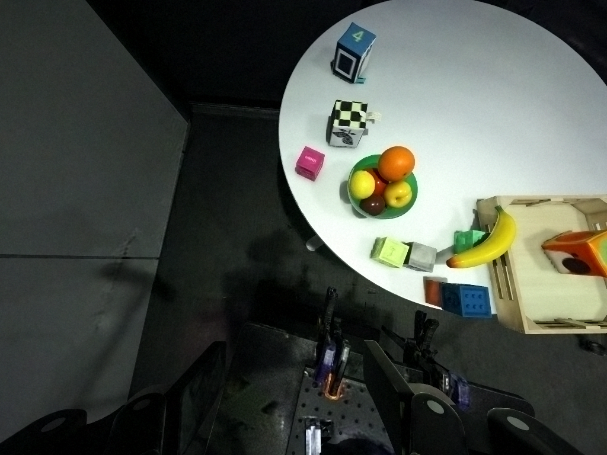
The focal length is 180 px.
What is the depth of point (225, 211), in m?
1.237
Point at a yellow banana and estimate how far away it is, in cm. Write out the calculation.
Location: (471, 259)
Edge pixels: (466, 267), (511, 216)
Size in the image = √((511 - 466)² + (267 - 216)²) = 68 px
Actual size ≈ 14.9 cm
Depth = focal length · actual size / size in the image = 180 · 14.9 / 68 = 39.4 cm
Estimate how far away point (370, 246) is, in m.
0.461
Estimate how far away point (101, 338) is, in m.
0.868
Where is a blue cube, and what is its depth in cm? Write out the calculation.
Location: (478, 299)
Edge pixels: (465, 283), (465, 316)
Size in the image = 316 - 283 = 33 px
Actual size ≈ 6.3 cm
Depth = focal length · actual size / size in the image = 180 · 6.3 / 33 = 34.4 cm
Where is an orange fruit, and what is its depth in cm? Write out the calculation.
Location: (395, 170)
Edge pixels: (396, 146), (396, 181)
Size in the image = 181 - 146 = 35 px
Actual size ≈ 7.0 cm
Depth = focal length · actual size / size in the image = 180 · 7.0 / 35 = 36.0 cm
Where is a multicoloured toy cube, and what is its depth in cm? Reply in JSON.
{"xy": [580, 251], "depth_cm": 39.2}
